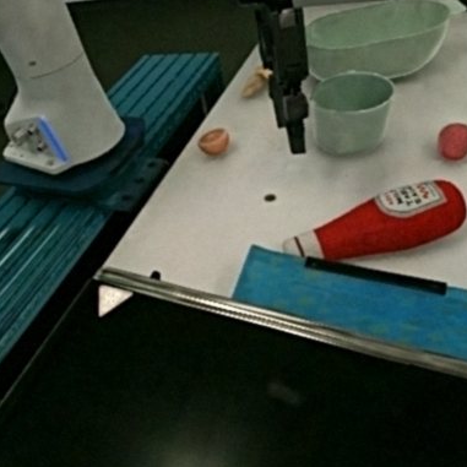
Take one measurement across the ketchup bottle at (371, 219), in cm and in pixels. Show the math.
Real size ≈ 6.7 cm
Edges: (366, 201), (382, 253)
Apparent size = √((382 - 366)² + (253 - 201)²) = 54 px
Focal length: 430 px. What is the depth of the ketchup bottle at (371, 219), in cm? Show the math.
Distance = focal length × real size / apparent size = 430 × 6.7 / 54 = 53.4 cm
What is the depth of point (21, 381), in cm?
29.9
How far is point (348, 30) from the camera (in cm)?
88.6
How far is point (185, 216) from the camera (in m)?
0.680
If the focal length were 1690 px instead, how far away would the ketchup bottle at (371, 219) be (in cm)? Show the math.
Distance = focal length × real size / apparent size = 1690 × 6.7 / 54 = 209.7 cm
